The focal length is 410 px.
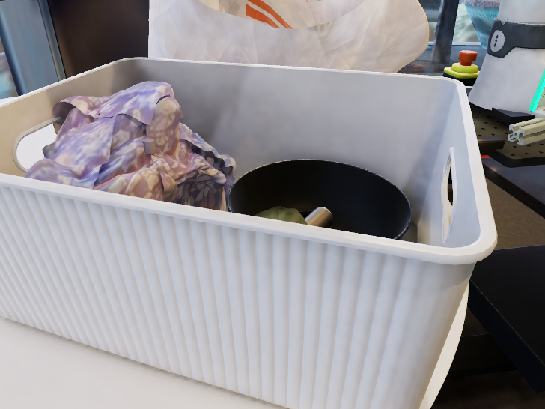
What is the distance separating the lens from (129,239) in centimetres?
23.8

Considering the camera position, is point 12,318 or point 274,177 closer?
point 12,318

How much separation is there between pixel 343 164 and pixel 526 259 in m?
1.147

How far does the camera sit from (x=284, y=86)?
18.08 inches

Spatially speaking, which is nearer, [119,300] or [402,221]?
[119,300]

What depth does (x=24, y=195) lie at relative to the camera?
0.815ft

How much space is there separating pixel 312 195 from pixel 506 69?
1.506ft

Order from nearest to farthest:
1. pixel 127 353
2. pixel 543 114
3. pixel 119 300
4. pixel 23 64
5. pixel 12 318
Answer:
pixel 119 300 → pixel 127 353 → pixel 12 318 → pixel 543 114 → pixel 23 64

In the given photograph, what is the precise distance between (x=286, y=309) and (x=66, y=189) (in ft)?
0.456

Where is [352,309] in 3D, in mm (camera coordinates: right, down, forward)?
(42, 55, 216)

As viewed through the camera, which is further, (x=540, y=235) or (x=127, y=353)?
(x=540, y=235)

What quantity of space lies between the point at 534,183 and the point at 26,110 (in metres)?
0.622

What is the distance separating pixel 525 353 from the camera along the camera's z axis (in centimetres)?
104.9

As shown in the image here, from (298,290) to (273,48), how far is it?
0.384 meters

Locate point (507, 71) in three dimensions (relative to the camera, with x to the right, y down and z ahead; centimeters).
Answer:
(39.6, -22.4, 69.8)

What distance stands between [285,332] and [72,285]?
15.4cm

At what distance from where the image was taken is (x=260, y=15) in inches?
28.11

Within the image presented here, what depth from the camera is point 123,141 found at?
35.9cm

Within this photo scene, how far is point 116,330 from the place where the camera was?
30.1 cm

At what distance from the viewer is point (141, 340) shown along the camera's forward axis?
0.299 metres

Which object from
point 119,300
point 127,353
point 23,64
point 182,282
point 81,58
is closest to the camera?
point 182,282

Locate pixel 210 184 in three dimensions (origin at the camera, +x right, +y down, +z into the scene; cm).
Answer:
(-6.4, -2.1, 43.1)

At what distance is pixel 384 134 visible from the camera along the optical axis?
45.0 centimetres
